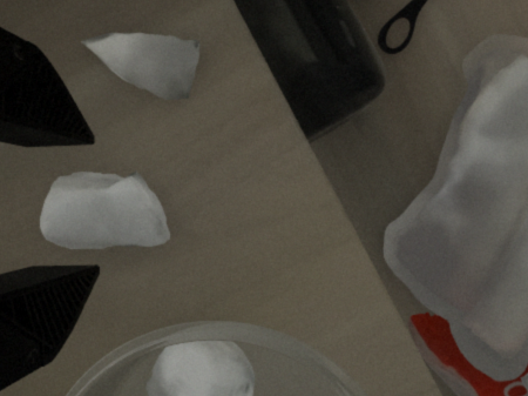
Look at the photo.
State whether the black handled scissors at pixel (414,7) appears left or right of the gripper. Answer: right
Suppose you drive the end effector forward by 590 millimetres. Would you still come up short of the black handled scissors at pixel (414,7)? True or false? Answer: false
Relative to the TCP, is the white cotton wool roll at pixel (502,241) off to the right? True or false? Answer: true
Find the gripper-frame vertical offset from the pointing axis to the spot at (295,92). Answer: up: 0.086 metres
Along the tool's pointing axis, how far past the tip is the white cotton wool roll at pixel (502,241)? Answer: 0.272 metres
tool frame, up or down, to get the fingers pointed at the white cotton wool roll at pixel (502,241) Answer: down
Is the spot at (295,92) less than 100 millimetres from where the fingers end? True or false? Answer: false
